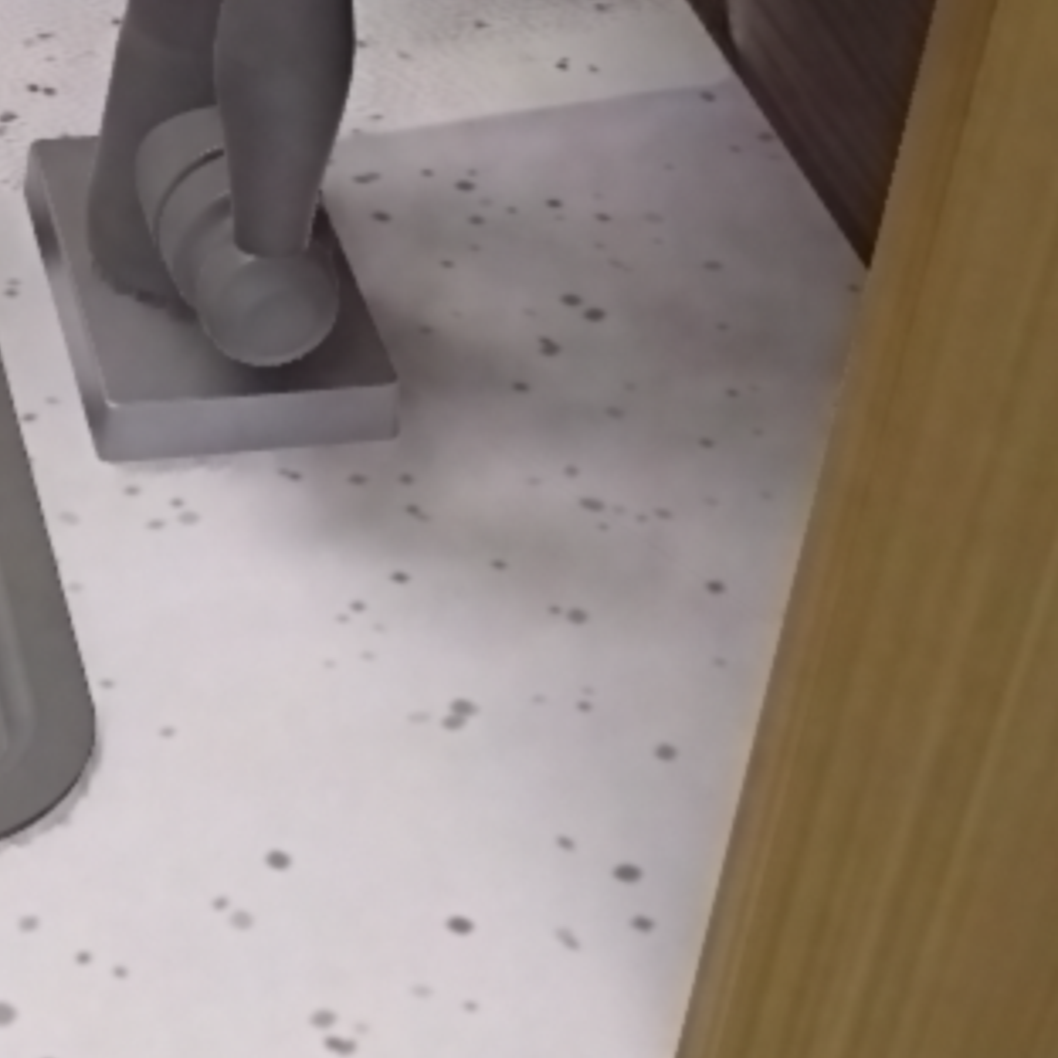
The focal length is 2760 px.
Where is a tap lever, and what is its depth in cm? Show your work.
Location: (262, 49)
Opposite edges: (217, 88), (348, 88)
Apparent size = 348 - 217 = 131 px
Physical size: about 2.0 cm
Distance from the camera = focal length * physical size / apparent size = 2760 * 2.0 / 131 = 42.1 cm
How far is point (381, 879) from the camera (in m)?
0.413
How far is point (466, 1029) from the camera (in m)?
0.391
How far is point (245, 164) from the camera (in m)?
0.437
